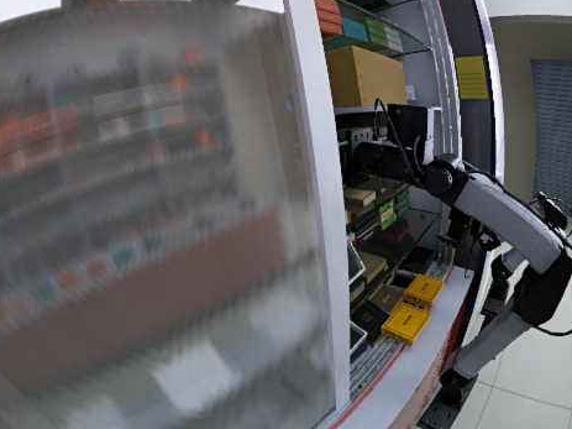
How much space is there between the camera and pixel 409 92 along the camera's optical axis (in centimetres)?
77.3

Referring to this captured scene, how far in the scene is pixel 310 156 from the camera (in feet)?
0.924

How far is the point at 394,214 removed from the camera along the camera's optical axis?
91.6 centimetres

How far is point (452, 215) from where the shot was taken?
2.178 ft

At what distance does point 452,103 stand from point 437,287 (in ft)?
2.081

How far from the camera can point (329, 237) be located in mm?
316

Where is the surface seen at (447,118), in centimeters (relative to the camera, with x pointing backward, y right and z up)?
(-75.7, 57.4, 33.9)

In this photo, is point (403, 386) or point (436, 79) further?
point (436, 79)

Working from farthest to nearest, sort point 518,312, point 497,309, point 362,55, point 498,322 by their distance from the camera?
point 497,309, point 362,55, point 498,322, point 518,312

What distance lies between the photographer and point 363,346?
2.097 feet

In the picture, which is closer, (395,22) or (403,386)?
(403,386)

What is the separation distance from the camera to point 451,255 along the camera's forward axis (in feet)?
2.988

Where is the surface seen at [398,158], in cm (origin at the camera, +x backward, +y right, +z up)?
(-36.6, 17.1, 8.4)

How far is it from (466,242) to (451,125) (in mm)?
467

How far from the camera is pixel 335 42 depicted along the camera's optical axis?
0.638 metres

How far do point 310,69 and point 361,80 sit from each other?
0.333 meters

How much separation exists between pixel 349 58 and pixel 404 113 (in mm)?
267
